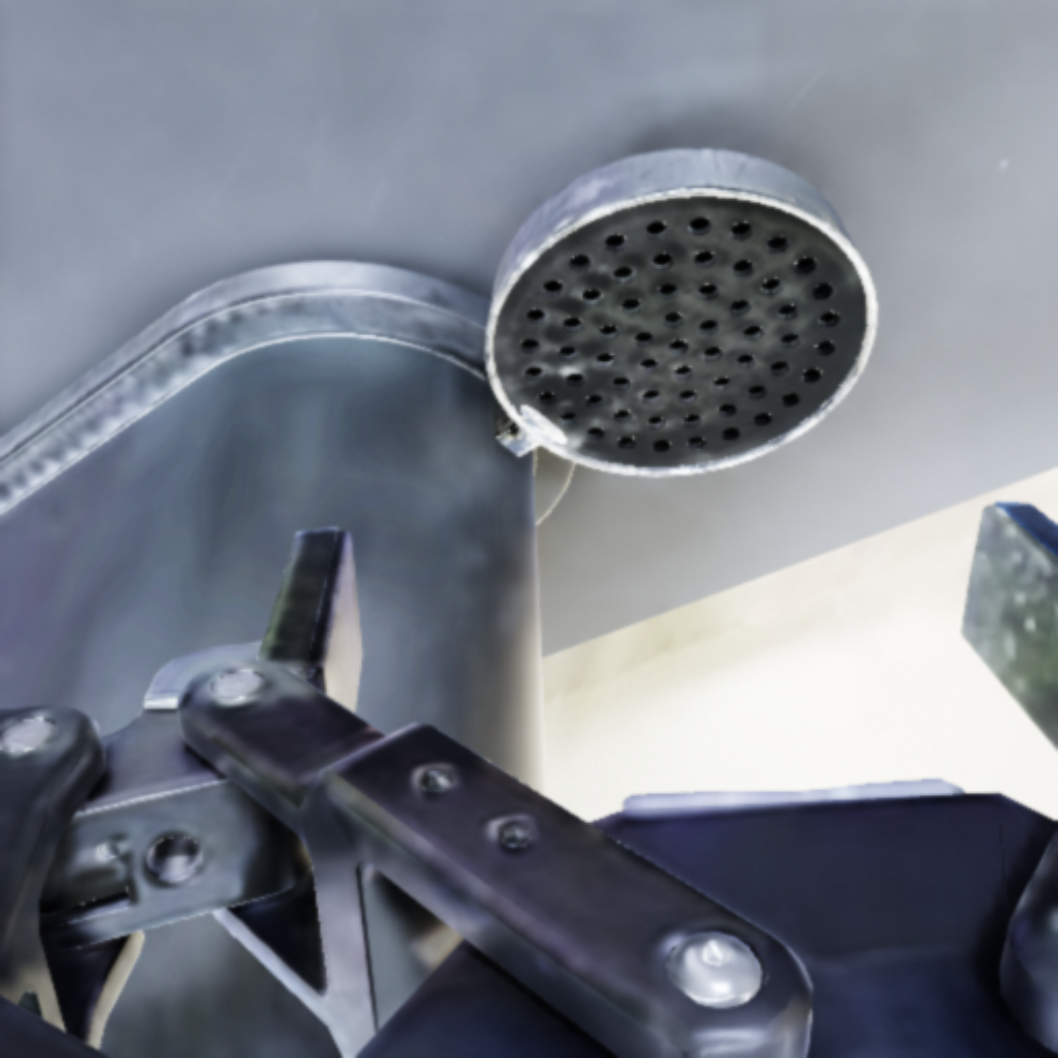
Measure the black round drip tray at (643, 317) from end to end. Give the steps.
Physical span ≈ 8.7 cm
Edges: (490, 310), (875, 310)
Span in pixels = 875 − 490 = 385 px
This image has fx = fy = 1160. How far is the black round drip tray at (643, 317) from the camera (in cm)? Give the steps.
Distance = focal length × physical span ÷ span in pixels = 1160 × 8.7 ÷ 385 = 26.2 cm
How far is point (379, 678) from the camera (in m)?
0.236
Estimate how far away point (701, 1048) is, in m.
0.068
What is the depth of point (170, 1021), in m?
0.197
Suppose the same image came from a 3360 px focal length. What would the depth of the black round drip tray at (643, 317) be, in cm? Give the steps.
Distance = focal length × physical span ÷ span in pixels = 3360 × 8.7 ÷ 385 = 75.9 cm
